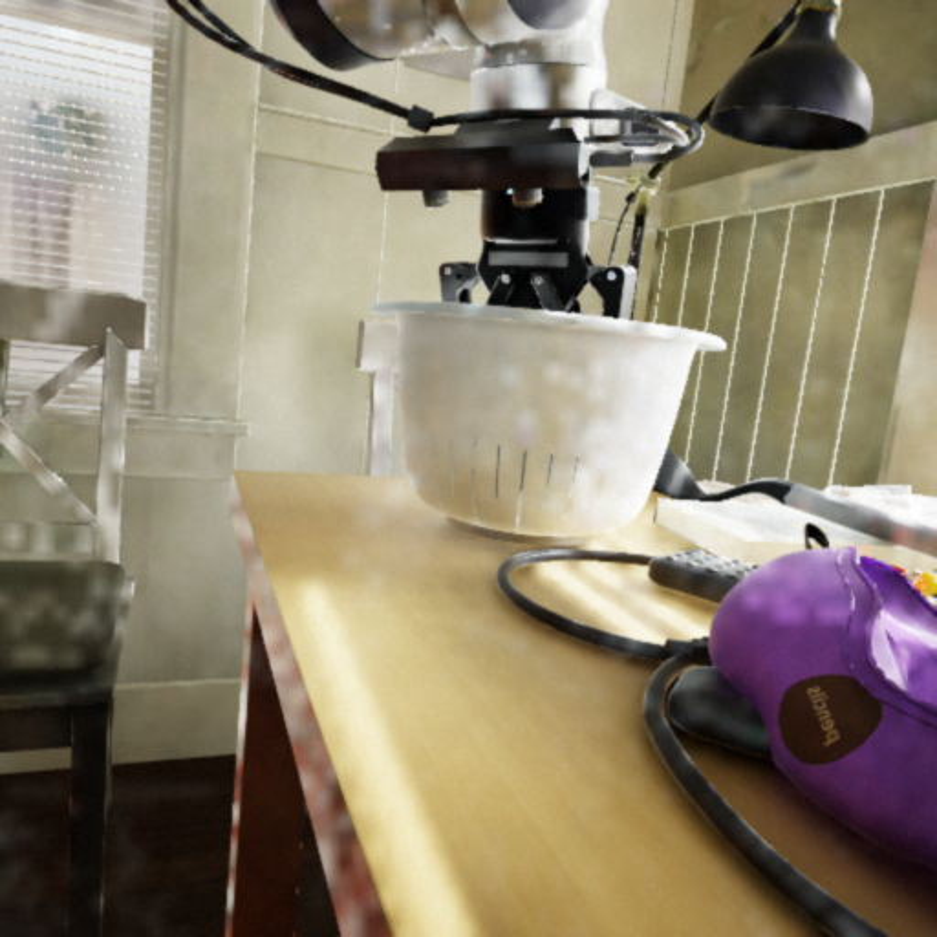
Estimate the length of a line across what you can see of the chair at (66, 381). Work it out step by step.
Physical span ≈ 42.5 cm
Edge pixels: (48, 552), (76, 287)
Span in the image = sqrt((76 - 48)^2 + (552 - 287)^2) = 266 px
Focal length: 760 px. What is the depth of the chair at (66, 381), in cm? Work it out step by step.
Distance from the camera = focal length * physical span / span in the image = 760 * 42.5 / 266 = 121.4 cm
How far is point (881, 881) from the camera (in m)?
0.211
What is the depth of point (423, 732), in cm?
26.6
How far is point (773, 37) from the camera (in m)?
1.159
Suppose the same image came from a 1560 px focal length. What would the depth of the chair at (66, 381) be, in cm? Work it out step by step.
Distance from the camera = focal length * physical span / span in the image = 1560 * 42.5 / 266 = 249.2 cm
